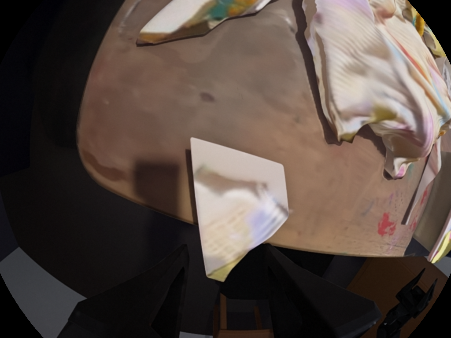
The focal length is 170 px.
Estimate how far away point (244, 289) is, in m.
0.776
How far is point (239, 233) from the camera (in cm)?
9.3
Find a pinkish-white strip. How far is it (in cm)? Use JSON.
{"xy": [416, 199], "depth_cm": 12.0}
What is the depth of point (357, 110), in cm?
8.4
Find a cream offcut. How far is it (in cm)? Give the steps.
Pixel: (228, 217)
Edge pixels: (196, 210), (287, 201)
Apparent size = sqrt((287 - 196)^2 + (210 - 201)^2) = 91 px
True size ≈ 4.9 cm
Depth = focal length * true size / apparent size = 170 * 4.9 / 91 = 9.2 cm
